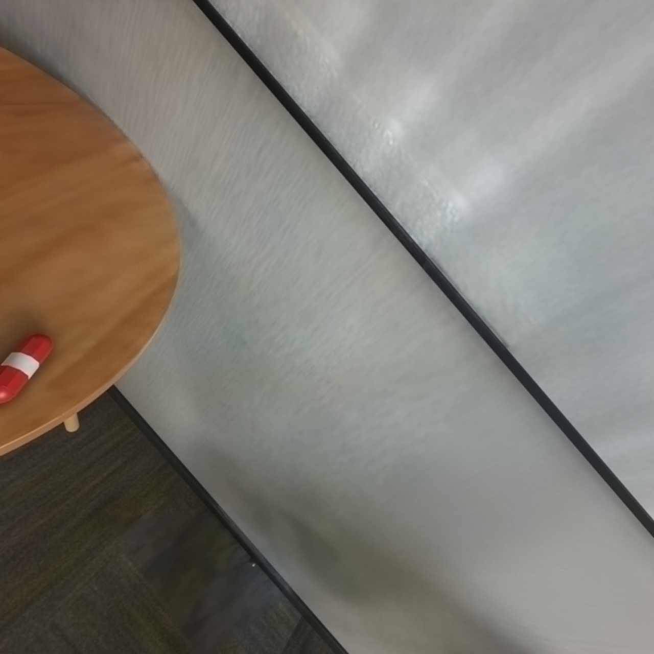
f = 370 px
Input: I'd like the distance from the camera to the red rounded cylinder seen at [26, 360]. Give it in centimeters. Digits only.
Output: 32.5
Input: I'd like the distance from the camera to the spot at pixel [85, 528]. Give it in centimeters. Digits only.
Output: 89.6
Input: I'd like the distance from the camera to the spot at pixel [566, 540]. Give it in centimeters. Digits only.
Output: 47.6
Input: I'd like the distance from the camera to the spot at pixel [368, 195]. Give it in centimeters. Digits only.
Output: 37.3
Input: I'd like the distance from the camera to the spot at pixel [462, 533]. Give it in centimeters. Digits only.
Output: 57.2
